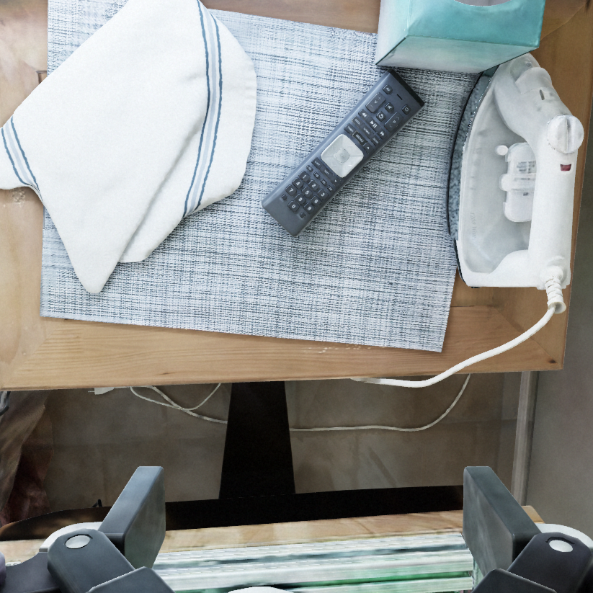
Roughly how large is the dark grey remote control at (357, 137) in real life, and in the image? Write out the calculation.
Actual size: about 18.7 cm
Endpoints: (276, 220), (409, 85)
Size in pixels = sqrt((409 - 276)^2 + (220 - 85)^2) = 190 px
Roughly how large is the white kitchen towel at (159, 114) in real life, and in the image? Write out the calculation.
Actual size: about 25.9 cm
Endpoints: (51, 218), (238, 41)
Size in pixels = sqrt((238 - 51)^2 + (218 - 41)^2) = 257 px
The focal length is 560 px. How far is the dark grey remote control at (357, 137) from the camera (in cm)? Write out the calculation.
Depth = focal length * actual size / size in pixels = 560 * 18.7 / 190 = 55.1 cm
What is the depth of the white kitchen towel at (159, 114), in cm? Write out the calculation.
Depth = focal length * actual size / size in pixels = 560 * 25.9 / 257 = 56.4 cm
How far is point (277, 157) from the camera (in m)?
0.588
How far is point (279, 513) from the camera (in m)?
0.632
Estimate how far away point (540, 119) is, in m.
0.487
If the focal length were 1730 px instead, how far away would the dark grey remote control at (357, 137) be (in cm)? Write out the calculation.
Depth = focal length * actual size / size in pixels = 1730 * 18.7 / 190 = 170.3 cm
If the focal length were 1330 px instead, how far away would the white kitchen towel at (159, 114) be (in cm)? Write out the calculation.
Depth = focal length * actual size / size in pixels = 1330 * 25.9 / 257 = 134.0 cm
